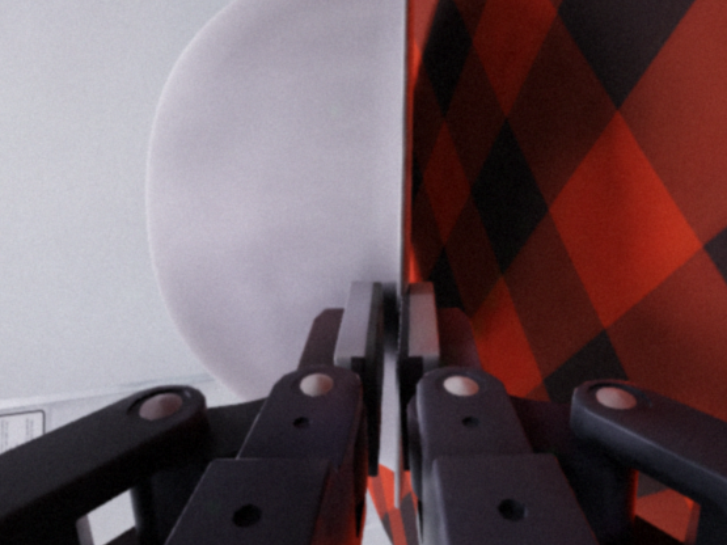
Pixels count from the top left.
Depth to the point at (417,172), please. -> 285 mm
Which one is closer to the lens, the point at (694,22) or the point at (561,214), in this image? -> the point at (694,22)
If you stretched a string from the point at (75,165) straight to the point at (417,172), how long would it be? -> 1385 mm
